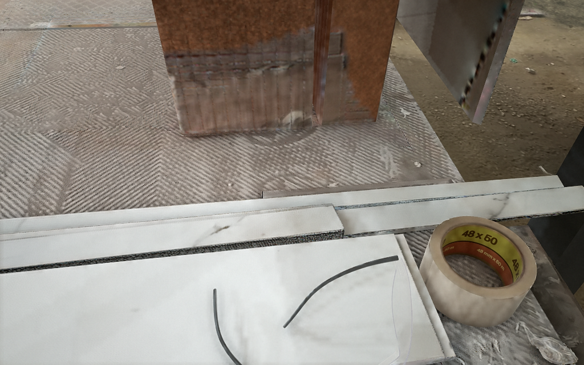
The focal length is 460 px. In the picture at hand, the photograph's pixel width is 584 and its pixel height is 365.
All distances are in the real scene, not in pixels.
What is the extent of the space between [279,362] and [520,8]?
413 millimetres

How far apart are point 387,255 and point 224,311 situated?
0.174 meters

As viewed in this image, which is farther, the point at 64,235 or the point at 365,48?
the point at 365,48

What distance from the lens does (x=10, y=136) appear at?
64.2 centimetres

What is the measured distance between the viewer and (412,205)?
1.848 ft

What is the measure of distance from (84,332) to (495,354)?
374 millimetres

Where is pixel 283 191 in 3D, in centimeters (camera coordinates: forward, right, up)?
(57.5, -1.1, -1.1)

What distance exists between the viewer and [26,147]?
62.6cm

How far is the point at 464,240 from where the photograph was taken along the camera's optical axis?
0.502 meters

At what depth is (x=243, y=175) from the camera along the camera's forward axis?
1.978 feet

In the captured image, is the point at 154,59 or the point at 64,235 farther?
the point at 154,59

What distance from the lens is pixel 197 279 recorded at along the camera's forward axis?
0.444 metres

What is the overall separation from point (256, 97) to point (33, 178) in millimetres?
303

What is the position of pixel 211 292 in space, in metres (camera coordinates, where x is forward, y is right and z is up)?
(0.434, -0.076, -0.103)

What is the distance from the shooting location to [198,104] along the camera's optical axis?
0.628 m

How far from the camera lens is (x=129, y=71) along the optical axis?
0.783m

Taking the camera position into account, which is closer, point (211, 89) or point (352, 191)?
point (352, 191)
